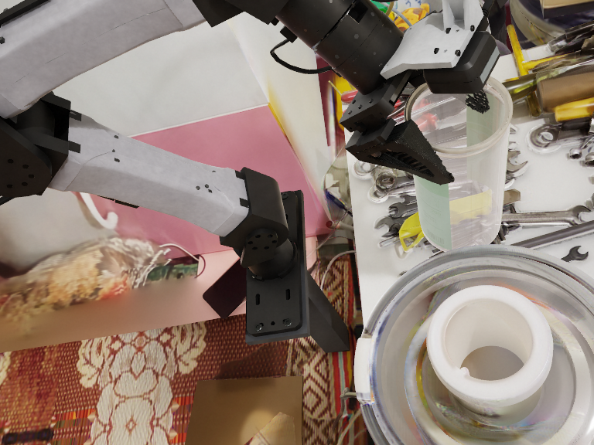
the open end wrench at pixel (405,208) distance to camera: 75.3 centimetres
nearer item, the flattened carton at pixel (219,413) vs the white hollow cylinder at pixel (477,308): the white hollow cylinder
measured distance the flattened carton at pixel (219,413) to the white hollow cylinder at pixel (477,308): 73.5 centimetres
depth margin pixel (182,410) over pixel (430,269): 58.2 centimetres
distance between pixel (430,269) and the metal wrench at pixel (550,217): 29.4 centimetres
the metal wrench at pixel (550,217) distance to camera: 68.3 centimetres
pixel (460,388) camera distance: 35.4 centimetres
